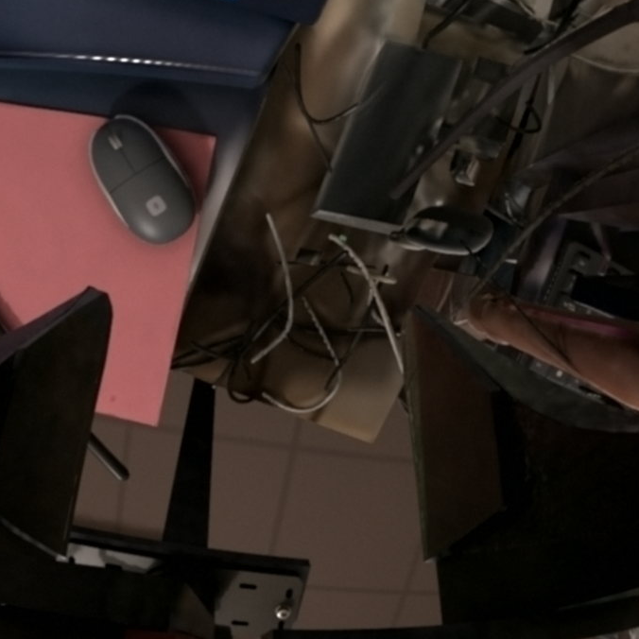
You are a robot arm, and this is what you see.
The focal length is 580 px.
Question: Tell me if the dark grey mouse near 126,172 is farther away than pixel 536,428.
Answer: yes

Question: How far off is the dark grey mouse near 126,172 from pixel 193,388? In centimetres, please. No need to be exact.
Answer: 68 centimetres

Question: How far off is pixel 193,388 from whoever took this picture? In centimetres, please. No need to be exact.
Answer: 99 centimetres

